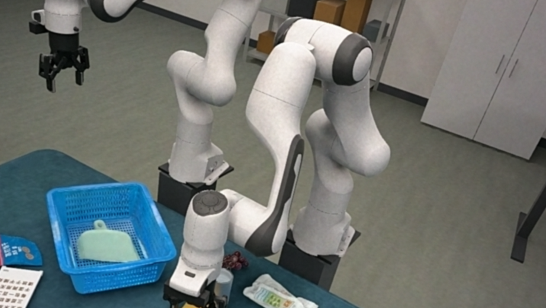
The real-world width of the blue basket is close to 0.3 m.
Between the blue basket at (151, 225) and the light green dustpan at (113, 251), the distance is 0.1 m.
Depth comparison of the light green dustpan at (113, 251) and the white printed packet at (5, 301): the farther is the light green dustpan.
